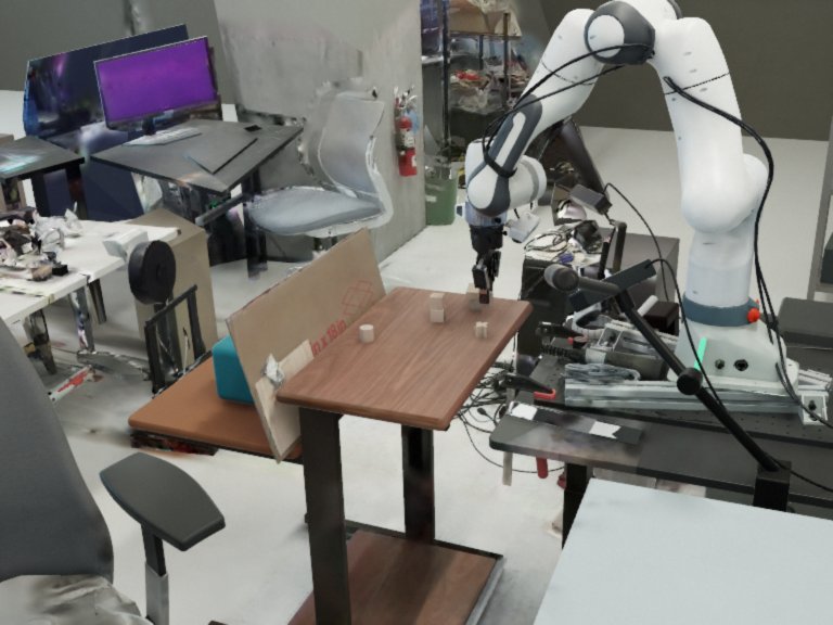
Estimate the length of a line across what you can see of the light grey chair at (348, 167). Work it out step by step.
Physical size ≈ 61.2 cm
Edges: (305, 235), (382, 117)
Size in pixels = √((382 - 305)² + (235 - 117)²) = 141 px
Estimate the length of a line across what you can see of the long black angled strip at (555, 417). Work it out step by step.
Physical size ≈ 24.5 cm
Edges: (508, 407), (639, 437)
Size in pixels = √((639 - 508)² + (437 - 407)²) = 134 px
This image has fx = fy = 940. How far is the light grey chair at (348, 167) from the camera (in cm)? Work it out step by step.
Depth = focal length · physical size / size in pixels = 940 · 61.2 / 141 = 408.0 cm
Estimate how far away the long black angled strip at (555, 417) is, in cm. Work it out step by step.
Depth = focal length · physical size / size in pixels = 940 · 24.5 / 134 = 171.9 cm
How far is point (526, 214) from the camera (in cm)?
202.4
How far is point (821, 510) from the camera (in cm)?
240.3
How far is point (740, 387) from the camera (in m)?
1.662
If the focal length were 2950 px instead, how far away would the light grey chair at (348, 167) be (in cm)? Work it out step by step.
Depth = focal length · physical size / size in pixels = 2950 · 61.2 / 141 = 1280.4 cm
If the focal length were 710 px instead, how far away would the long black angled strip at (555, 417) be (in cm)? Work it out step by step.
Depth = focal length · physical size / size in pixels = 710 · 24.5 / 134 = 129.8 cm
